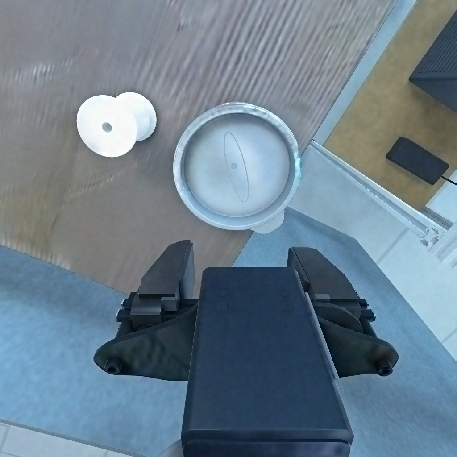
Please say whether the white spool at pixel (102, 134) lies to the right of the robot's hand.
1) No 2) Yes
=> 1
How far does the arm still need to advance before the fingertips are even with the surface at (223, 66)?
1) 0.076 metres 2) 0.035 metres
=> 1
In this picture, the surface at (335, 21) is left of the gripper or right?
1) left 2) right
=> 2
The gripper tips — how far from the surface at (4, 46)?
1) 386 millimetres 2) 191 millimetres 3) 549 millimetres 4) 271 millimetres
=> 2
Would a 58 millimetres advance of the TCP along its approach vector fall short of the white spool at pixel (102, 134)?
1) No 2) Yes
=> 1
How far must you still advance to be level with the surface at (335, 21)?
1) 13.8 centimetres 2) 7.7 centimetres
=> 2
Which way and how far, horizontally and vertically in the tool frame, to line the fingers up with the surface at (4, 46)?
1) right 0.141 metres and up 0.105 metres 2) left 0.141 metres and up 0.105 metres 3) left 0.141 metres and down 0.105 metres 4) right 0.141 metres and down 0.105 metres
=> 2
